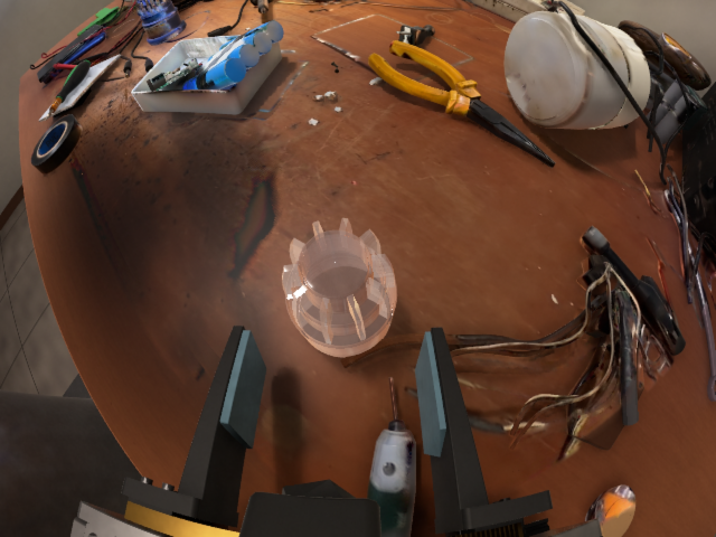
The distance from the spot at pixel (90, 100) to the clear plastic cap @ (345, 297) is 40 cm.
The distance from the blue battery pack @ (210, 77) to the yellow pliers @ (465, 100) is 18 cm.
The distance from the spot at pixel (158, 436) to the white round lamp @ (573, 83) is 32 cm.
The distance from the spot at pixel (217, 406) to the spot at pixel (486, 396) is 13 cm.
The distance from the spot at pixel (298, 173) to the spot at pixel (191, 467) is 17 cm.
The white round lamp @ (573, 83) lies at roughly 14 cm from the camera.
